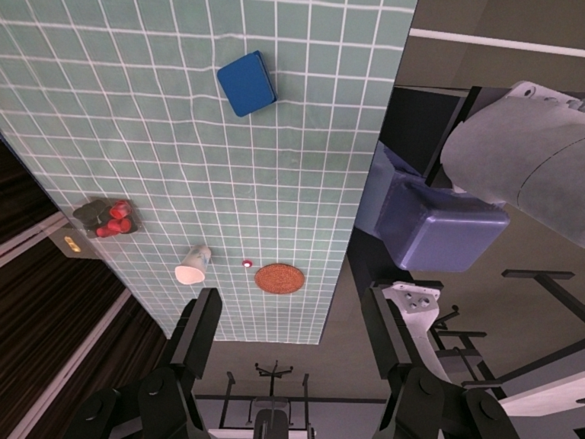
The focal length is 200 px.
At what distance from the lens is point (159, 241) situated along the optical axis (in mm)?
522

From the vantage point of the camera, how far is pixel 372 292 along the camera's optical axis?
0.105 m

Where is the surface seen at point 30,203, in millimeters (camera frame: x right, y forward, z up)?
(-938, 700, 59)

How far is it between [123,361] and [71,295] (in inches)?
16.76

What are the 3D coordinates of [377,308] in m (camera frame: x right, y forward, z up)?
(0.043, 0.098, -0.045)

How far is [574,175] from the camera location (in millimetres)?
201

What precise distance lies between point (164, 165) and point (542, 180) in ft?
1.881

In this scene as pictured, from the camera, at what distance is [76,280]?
82.8 cm

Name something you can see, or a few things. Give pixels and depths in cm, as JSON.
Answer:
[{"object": "brown woven round coaster", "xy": [285, 283], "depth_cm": 61.7}, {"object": "white paper cup", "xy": [193, 261], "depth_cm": 47.5}, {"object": "blue box", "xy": [238, 84], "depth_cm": 26.2}, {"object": "clear box", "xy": [110, 230], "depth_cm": 39.4}]

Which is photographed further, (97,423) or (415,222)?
(415,222)

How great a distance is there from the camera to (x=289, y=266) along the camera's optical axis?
0.570 metres

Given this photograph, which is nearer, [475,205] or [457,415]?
[457,415]

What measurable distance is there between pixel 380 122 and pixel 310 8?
19.0cm

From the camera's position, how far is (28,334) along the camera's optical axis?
0.680 meters

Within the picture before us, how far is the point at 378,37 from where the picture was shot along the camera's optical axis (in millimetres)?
277

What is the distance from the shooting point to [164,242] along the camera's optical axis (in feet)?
1.722

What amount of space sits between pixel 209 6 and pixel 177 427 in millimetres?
410

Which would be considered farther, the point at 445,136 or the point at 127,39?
the point at 445,136
